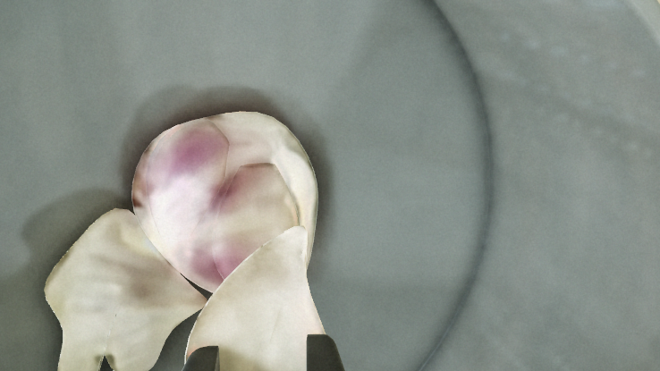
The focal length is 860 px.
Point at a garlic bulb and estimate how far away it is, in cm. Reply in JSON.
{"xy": [187, 226], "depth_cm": 19.5}
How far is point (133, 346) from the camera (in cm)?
19.9
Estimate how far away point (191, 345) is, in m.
0.11
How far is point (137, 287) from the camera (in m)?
0.20
